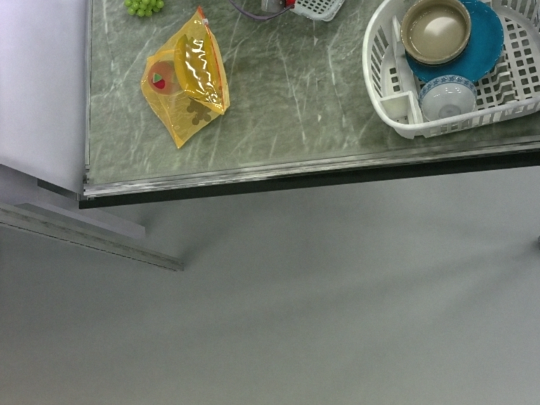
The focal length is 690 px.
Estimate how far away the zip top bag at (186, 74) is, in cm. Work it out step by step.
Actual span: about 21.2 cm
Endpoints: (165, 42), (215, 118)
Span in pixels = sqrt((215 - 165)^2 + (118 - 42)^2) = 91 px
Distance from the camera = focal length * actual span / span in pixels = 690 * 21.2 / 91 = 160.7 cm
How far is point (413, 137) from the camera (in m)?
1.534
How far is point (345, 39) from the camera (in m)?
1.664
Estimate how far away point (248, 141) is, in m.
1.678
